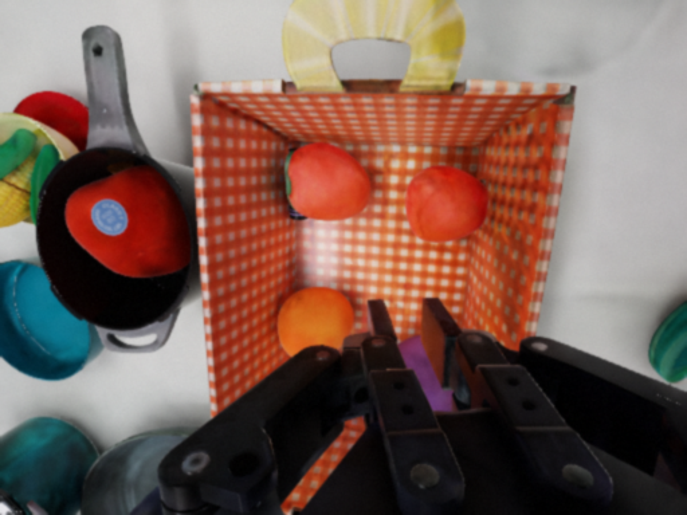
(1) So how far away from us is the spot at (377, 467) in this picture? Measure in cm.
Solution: About 7.9cm.
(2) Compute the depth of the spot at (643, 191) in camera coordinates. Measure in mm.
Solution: About 259mm.
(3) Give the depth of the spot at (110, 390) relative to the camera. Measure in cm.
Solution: About 38.6cm.
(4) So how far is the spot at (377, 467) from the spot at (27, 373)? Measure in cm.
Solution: About 41.1cm.
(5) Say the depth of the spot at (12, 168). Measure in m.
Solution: About 0.270m.
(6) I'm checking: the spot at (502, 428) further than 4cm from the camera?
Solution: Yes.
